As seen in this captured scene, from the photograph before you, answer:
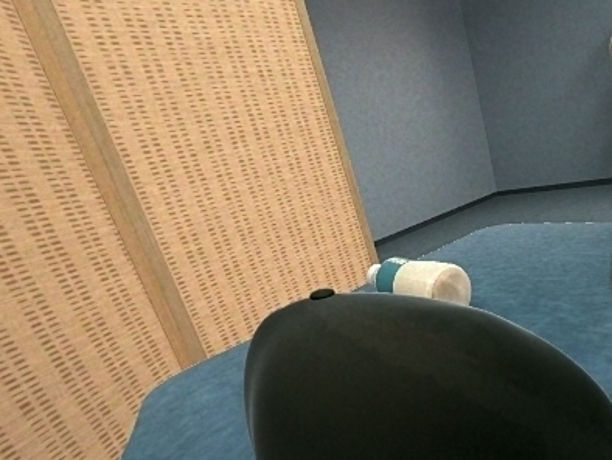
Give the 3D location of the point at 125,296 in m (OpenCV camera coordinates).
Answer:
(-0.350, 0.143, 0.727)

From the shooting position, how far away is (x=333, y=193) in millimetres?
944

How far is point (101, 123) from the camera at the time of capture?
752 mm

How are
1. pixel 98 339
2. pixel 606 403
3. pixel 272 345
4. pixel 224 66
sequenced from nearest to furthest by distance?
pixel 606 403 → pixel 272 345 → pixel 98 339 → pixel 224 66

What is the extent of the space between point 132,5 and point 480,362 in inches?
37.48

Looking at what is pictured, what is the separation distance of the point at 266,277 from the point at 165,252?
23.9 centimetres

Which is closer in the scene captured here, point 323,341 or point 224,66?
point 323,341

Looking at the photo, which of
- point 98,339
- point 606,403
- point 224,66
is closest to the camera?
point 606,403

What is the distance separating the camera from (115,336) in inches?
27.58

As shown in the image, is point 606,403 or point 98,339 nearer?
point 606,403

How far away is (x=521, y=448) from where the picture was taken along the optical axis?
0.094m

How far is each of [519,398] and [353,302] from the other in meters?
0.086

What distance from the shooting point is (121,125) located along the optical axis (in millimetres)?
767

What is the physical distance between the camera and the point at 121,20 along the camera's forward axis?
0.775 meters

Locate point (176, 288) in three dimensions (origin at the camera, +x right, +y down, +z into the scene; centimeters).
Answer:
(-27.4, 14.1, 78.7)

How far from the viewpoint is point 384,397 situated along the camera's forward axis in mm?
112

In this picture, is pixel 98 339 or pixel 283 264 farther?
pixel 283 264

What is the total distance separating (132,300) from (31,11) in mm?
574

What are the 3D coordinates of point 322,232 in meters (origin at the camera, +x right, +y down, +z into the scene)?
(0.073, 0.013, 0.928)

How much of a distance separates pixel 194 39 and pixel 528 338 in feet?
3.020

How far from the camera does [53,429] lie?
60.9 cm

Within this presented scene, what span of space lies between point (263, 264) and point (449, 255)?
499 mm

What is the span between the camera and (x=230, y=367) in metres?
0.415
